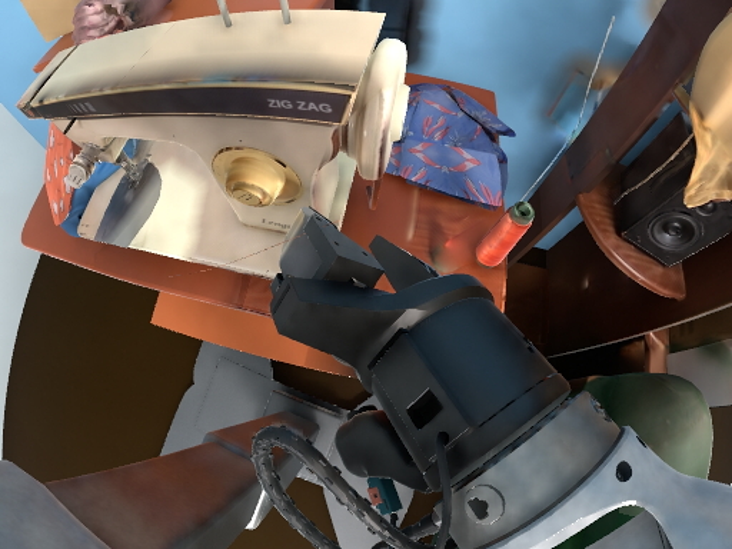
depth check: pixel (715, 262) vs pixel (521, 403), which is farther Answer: pixel (715, 262)
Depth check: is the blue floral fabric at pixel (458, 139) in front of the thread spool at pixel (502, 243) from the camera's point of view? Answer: nope
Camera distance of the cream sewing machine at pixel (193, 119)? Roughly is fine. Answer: approx. 18 cm
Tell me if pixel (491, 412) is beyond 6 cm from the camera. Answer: yep
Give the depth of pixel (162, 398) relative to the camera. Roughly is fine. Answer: approx. 97 cm
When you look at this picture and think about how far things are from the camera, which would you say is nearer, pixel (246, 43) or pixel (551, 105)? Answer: pixel (246, 43)
